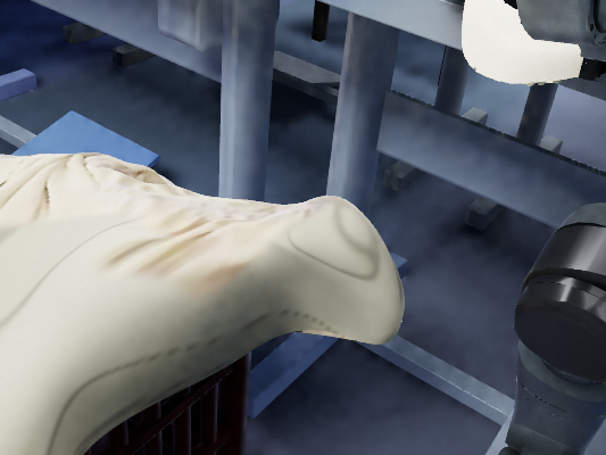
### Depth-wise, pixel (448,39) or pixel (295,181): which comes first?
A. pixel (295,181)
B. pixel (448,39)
B

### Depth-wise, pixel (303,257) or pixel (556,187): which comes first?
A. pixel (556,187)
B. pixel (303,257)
B

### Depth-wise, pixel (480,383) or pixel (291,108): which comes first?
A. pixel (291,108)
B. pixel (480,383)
B

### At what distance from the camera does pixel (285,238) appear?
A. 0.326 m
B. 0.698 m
B

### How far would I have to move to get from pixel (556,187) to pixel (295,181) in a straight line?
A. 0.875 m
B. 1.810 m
A

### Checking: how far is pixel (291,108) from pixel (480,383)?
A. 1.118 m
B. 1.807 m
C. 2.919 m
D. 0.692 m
A

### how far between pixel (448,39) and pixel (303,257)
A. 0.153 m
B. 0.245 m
B

